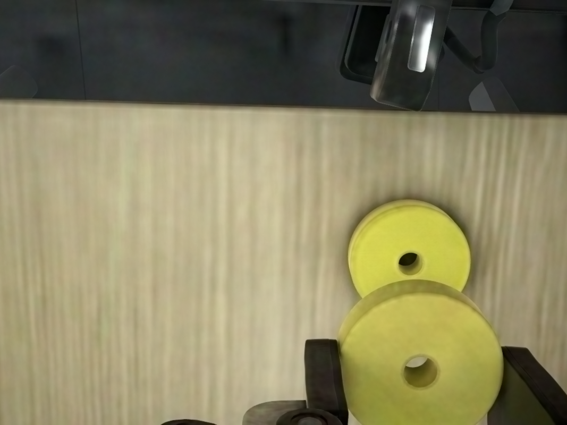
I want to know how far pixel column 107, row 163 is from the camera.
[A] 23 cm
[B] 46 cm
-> [A] 23 cm
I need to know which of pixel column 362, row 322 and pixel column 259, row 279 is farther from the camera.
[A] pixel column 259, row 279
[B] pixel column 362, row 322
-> [A] pixel column 259, row 279
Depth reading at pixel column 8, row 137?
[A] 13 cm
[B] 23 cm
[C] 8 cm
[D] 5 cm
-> [B] 23 cm
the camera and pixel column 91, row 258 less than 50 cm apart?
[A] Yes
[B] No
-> [A] Yes
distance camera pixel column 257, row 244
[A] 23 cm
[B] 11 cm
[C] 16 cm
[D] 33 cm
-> [A] 23 cm
